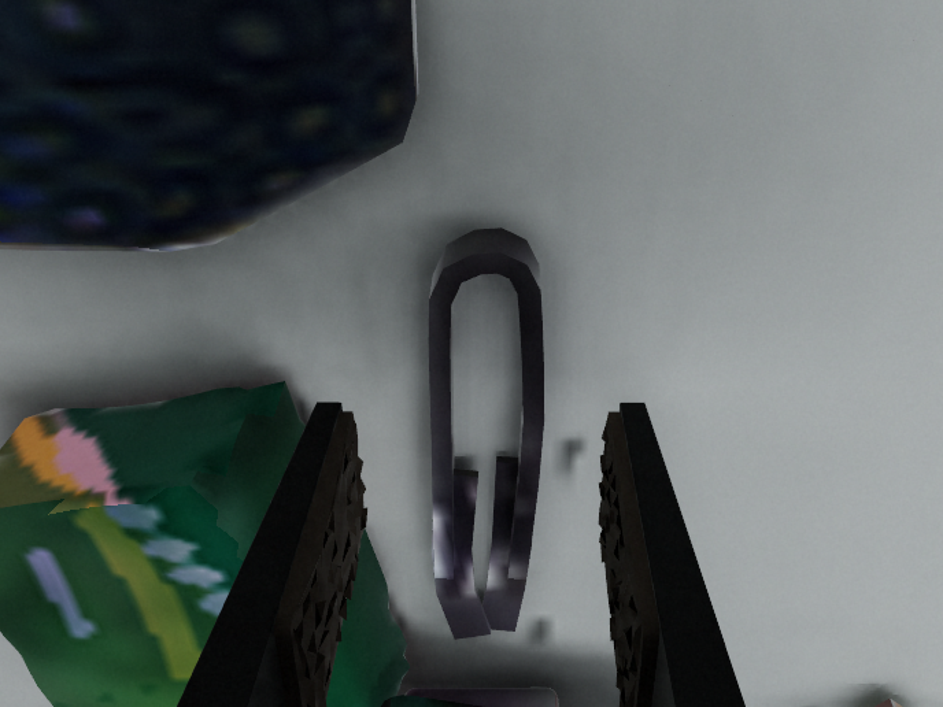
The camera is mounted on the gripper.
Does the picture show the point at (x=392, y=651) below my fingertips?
yes
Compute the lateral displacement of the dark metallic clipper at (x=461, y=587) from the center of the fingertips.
left: 0.7 cm
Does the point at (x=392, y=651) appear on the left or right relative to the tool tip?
left
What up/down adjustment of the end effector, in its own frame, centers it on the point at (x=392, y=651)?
down: 7.6 cm
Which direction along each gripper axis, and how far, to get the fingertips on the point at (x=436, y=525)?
left: 1.1 cm; down: 3.4 cm; forward: 2.3 cm
